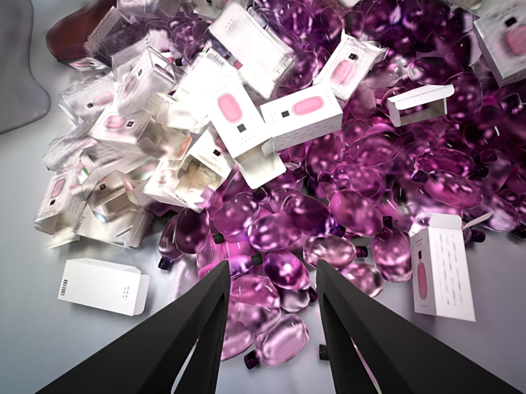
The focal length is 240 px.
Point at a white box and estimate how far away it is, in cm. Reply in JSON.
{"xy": [428, 255], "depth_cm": 22.0}
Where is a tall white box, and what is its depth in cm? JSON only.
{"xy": [241, 31], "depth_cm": 30.0}
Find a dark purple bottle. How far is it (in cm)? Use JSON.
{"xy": [321, 218], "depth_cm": 25.0}
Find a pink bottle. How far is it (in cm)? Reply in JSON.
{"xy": [363, 221], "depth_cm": 24.3}
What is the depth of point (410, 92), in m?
0.280
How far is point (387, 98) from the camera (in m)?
0.300
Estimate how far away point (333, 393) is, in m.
0.241
